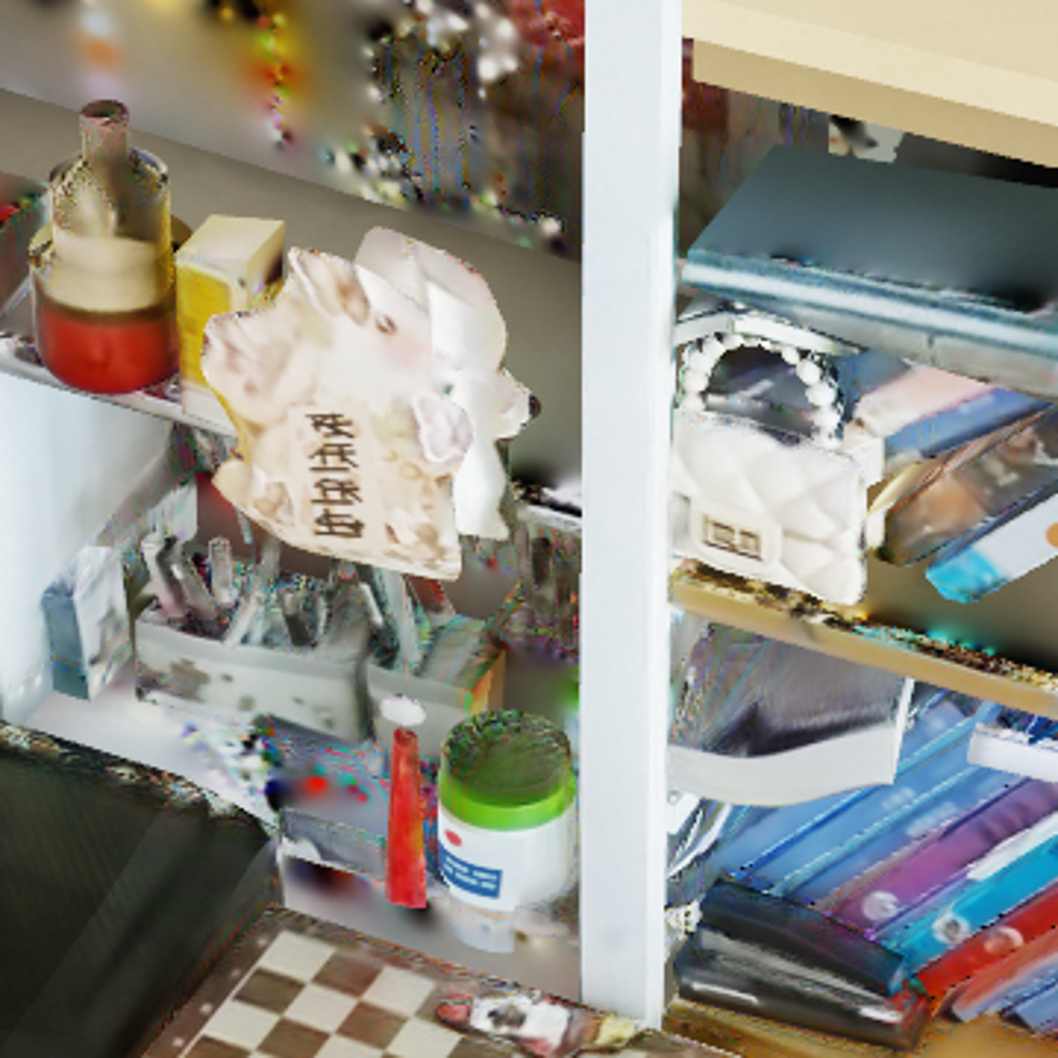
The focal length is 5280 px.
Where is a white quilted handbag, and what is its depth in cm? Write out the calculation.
Position in the image: (733, 521)
Opposite edges: (673, 466), (863, 470)
Span in pixels = sqrt((863 - 673)**2 + (470 - 466)**2) = 190 px
Actual span ~ 9.4 cm
Depth = focal length * actual span / span in pixels = 5280 * 9.4 / 190 = 261.2 cm
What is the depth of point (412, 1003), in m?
2.758
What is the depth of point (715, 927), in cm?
274.6
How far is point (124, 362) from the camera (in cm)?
275.1
